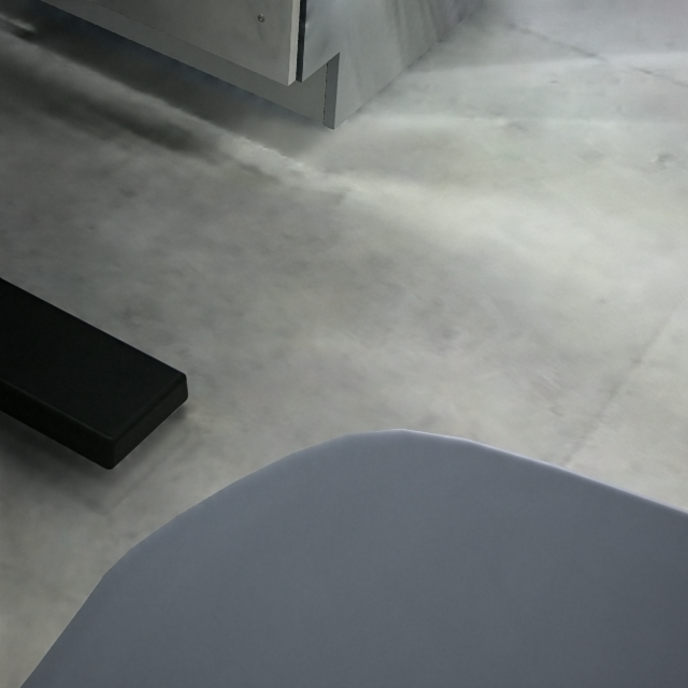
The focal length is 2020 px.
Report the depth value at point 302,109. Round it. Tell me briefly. The depth at point 302,109 is 134cm.
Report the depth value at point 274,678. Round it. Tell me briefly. The depth at point 274,678 is 39cm.
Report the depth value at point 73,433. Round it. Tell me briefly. The depth at point 73,433 is 107cm.
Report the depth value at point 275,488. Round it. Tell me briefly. The depth at point 275,488 is 43cm.
